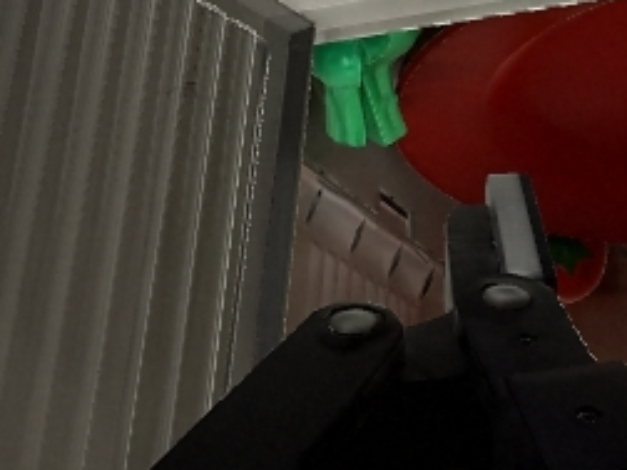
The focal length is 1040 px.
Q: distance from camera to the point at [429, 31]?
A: 33 cm
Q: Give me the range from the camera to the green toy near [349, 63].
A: 31 cm
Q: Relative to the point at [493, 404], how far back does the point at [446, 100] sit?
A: 27 cm
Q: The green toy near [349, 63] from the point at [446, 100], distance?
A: 7 cm
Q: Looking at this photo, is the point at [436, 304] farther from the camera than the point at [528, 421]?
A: Yes
